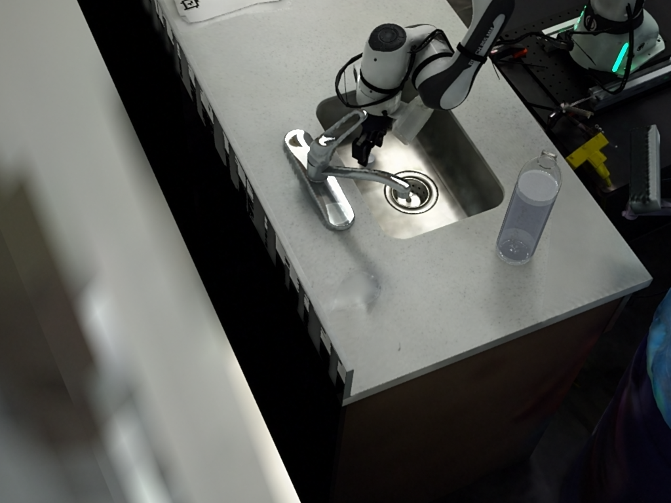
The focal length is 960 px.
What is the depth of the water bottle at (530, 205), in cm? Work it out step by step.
Physical size: about 7.1 cm
Endpoints: (510, 198), (549, 213)
Apparent size = sqrt((549 - 510)^2 + (213 - 198)^2) = 42 px
Distance from the camera = focal length * physical size / apparent size = 960 * 7.1 / 42 = 162.3 cm
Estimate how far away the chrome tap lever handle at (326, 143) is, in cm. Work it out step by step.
Physical size: about 13.1 cm
Endpoints: (311, 163), (356, 109)
Apparent size = sqrt((356 - 311)^2 + (163 - 109)^2) = 70 px
Distance from the camera = focal length * physical size / apparent size = 960 * 13.1 / 70 = 179.7 cm
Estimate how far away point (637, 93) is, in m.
2.205
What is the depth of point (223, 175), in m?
2.438
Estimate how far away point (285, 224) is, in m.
1.794
